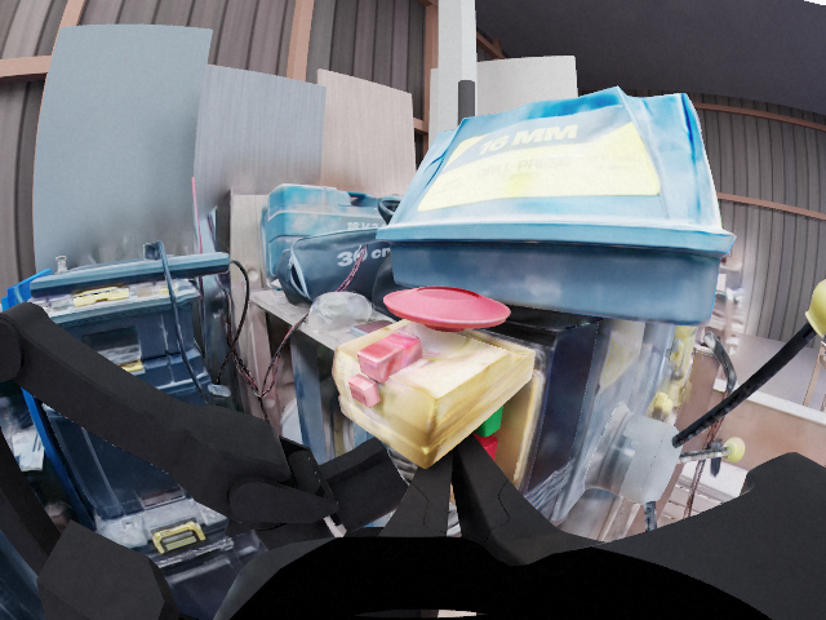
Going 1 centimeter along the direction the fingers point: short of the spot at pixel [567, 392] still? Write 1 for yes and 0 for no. 1
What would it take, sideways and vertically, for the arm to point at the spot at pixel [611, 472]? The move is 11.8 centimeters right and 8.8 centimeters down.
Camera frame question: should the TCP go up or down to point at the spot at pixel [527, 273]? The answer is up.
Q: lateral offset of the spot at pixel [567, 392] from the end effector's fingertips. Roughly 5.6 centimeters right.
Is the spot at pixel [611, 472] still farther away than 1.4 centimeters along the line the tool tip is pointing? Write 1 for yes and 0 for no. 1
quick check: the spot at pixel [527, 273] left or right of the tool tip Right, I think.
